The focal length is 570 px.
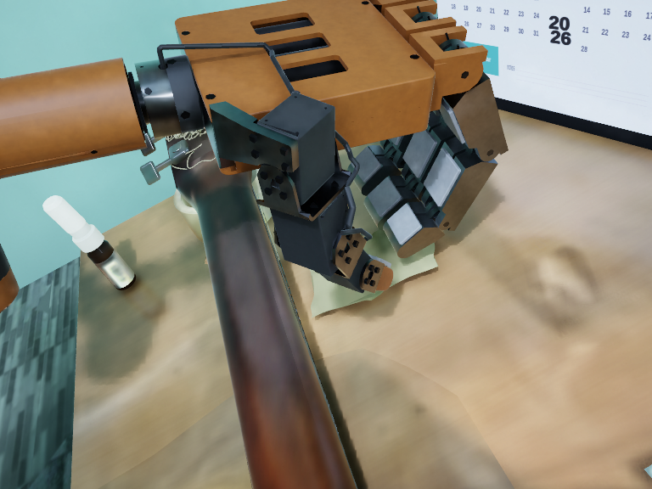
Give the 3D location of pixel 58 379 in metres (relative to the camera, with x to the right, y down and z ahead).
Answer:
(-0.753, 0.378, 1.592)

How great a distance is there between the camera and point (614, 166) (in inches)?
17.34

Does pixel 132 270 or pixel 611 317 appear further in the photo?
pixel 132 270

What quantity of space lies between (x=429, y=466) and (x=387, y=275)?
12.1cm

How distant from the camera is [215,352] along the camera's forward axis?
46.6 cm

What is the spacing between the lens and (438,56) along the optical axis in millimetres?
307

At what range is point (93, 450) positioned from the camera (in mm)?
443

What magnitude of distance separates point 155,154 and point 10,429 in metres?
0.91

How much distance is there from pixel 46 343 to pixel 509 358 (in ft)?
5.55

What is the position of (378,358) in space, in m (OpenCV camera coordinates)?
(0.037, 0.081, 0.401)

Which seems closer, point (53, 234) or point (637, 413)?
point (637, 413)

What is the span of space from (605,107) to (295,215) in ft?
1.01

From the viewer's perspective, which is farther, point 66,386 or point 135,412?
point 66,386

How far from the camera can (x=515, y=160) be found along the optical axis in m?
0.49

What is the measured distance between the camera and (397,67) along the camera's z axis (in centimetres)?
30.9

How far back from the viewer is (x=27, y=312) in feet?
6.18

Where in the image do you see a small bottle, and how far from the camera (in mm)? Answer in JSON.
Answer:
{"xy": [107, 256], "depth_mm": 544}

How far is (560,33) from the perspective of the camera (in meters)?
0.45
